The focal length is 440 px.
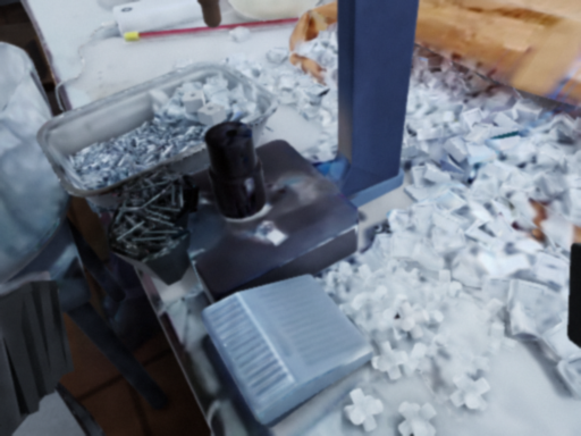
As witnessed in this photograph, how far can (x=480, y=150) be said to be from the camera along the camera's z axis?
0.36 m

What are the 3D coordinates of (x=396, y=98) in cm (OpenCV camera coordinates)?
(7.4, -8.4, 31.2)

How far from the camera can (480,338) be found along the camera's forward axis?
27.0 cm

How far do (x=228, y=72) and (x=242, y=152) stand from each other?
0.686 feet

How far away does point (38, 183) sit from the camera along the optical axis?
0.56 meters

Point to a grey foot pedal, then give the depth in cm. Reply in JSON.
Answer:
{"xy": [255, 341], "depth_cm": 24.7}

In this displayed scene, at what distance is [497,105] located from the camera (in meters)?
0.39

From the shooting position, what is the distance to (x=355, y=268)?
1.038 ft

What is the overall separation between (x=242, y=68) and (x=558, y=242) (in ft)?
1.24

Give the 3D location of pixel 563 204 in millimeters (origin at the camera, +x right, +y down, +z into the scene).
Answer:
(195, -9, 317)

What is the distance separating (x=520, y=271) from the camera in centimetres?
29.1

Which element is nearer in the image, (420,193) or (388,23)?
(388,23)

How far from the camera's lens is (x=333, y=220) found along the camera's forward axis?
1.033ft

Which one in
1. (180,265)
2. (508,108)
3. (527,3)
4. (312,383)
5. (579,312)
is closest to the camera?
(579,312)

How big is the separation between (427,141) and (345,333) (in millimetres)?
211

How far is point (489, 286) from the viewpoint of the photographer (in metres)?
0.29

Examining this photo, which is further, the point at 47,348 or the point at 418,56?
the point at 418,56

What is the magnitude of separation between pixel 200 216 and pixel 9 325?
260mm
